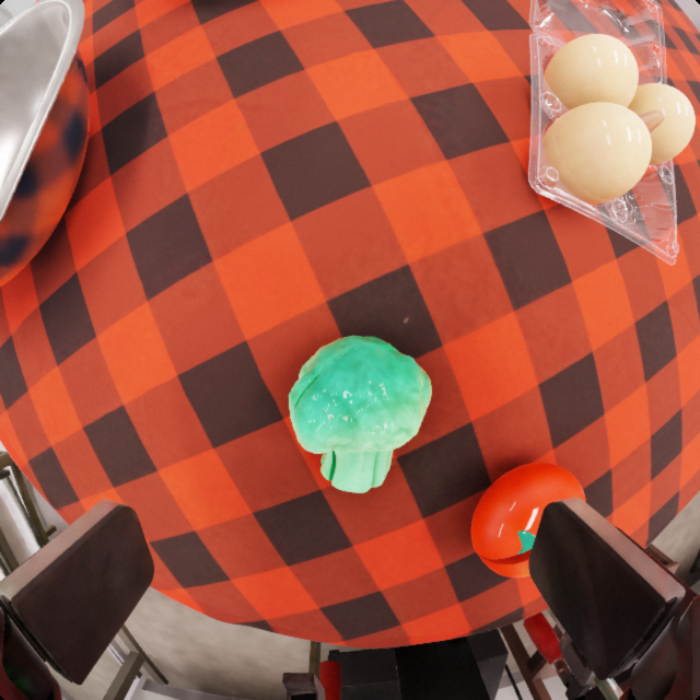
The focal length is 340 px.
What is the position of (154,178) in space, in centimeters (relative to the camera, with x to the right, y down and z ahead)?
(-10.0, -8.8, 13.8)

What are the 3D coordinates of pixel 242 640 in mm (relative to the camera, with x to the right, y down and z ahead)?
(-461, 1242, 1020)

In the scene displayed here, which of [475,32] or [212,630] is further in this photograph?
[212,630]

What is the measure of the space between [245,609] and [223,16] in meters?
0.374

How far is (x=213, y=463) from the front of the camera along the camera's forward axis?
153mm

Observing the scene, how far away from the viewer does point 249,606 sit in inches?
6.46

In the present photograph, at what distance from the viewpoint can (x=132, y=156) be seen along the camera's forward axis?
0.136m

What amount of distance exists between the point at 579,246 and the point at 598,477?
0.452 feet

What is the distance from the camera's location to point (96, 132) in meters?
0.133

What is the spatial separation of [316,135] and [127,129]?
0.113 m

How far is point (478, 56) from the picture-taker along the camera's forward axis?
0.132 m

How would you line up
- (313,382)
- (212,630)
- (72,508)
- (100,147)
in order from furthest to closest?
(212,630) → (72,508) → (100,147) → (313,382)

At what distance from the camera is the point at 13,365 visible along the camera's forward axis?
0.479 ft

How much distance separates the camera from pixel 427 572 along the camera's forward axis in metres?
0.163

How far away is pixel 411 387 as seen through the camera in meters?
0.113

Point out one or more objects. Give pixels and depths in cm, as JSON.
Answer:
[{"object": "egg", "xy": [611, 143], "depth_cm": 8.3}, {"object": "red tomato", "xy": [511, 569], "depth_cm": 11.6}]

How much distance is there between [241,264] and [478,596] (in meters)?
0.238

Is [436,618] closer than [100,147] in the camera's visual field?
No
